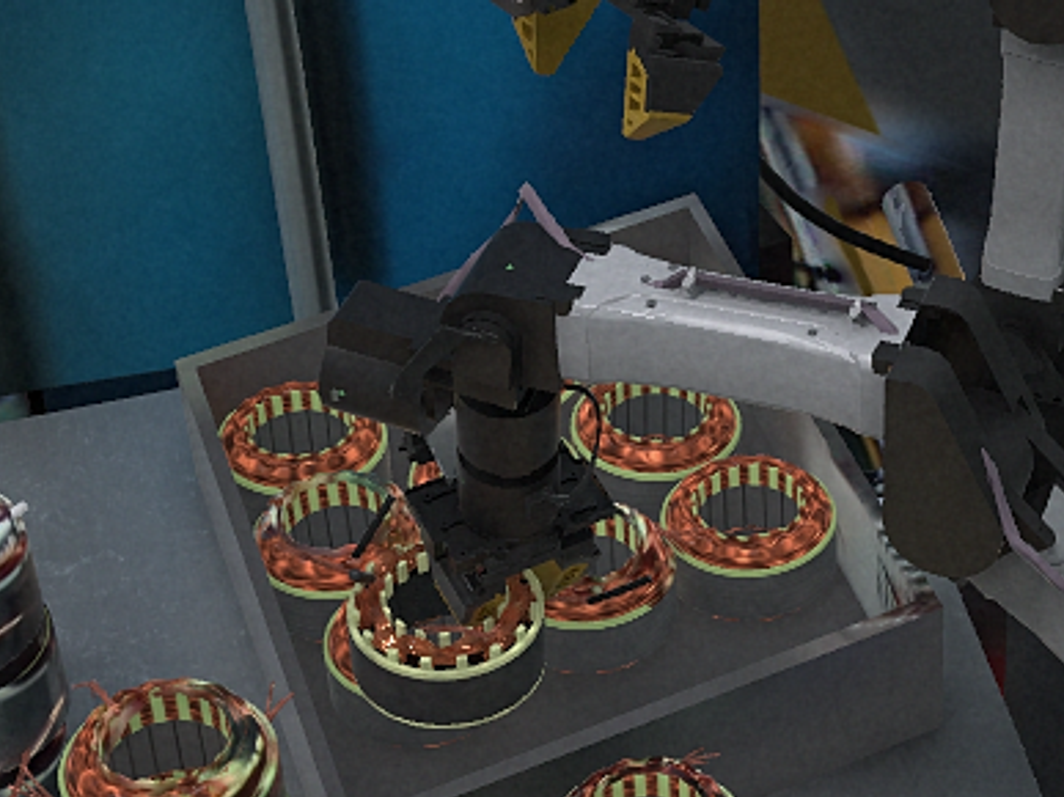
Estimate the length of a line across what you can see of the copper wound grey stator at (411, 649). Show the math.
Physical size ≈ 10.8 cm
Edges: (411, 544), (411, 724)
Size in pixels = 724 - 544 = 180 px
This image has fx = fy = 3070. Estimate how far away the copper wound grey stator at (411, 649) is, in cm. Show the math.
Depth = focal length · physical size / size in pixels = 3070 · 10.8 / 180 = 184.2 cm
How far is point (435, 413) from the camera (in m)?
1.652
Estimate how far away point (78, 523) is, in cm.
206.5
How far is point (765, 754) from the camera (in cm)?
183.9
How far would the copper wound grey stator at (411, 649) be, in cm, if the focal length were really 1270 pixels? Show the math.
Depth = focal length · physical size / size in pixels = 1270 · 10.8 / 180 = 76.2 cm
